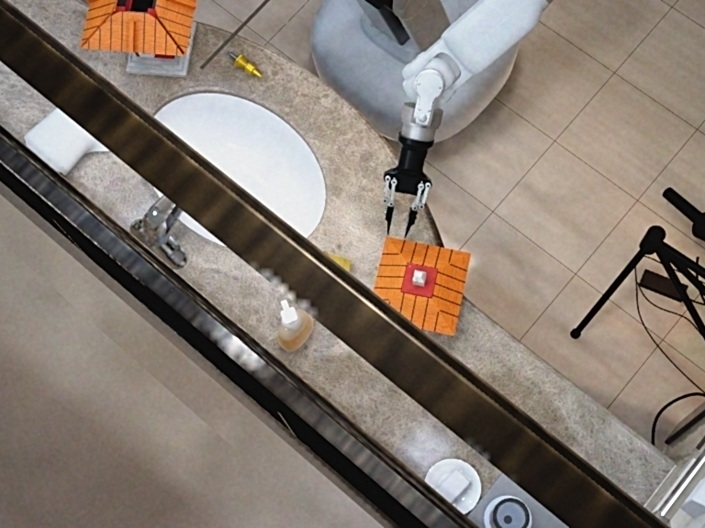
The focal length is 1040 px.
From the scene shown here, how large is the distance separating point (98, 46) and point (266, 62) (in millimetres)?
386

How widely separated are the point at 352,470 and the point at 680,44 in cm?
167.8

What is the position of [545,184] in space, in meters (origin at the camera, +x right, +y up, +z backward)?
(0.575, 0.236, -3.100)

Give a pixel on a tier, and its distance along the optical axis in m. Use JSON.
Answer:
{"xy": [433, 293], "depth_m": 2.005}

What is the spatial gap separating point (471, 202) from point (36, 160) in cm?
140.0

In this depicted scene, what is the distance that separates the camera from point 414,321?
6.614 ft

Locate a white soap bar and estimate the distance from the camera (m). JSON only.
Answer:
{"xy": [447, 490], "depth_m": 2.027}

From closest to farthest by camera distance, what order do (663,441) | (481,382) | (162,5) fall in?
(481,382), (162,5), (663,441)

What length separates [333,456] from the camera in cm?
265.9

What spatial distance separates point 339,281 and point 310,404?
115.1 centimetres

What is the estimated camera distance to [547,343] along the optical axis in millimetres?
2948

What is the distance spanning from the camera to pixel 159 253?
2.216 metres

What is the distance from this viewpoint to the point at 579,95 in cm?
318.5

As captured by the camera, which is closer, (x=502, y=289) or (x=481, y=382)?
(x=481, y=382)

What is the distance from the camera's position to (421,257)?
2041 mm

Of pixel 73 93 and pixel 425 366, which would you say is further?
pixel 73 93

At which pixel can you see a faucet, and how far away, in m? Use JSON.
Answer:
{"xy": [158, 213], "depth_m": 2.146}

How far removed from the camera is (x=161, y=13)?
85.77 inches

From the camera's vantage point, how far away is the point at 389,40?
9.543 feet

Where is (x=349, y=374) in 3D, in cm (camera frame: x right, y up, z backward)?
(-0.7, -22.8, -213.6)

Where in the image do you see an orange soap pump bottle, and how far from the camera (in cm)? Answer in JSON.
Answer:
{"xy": [290, 339], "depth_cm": 208.2}
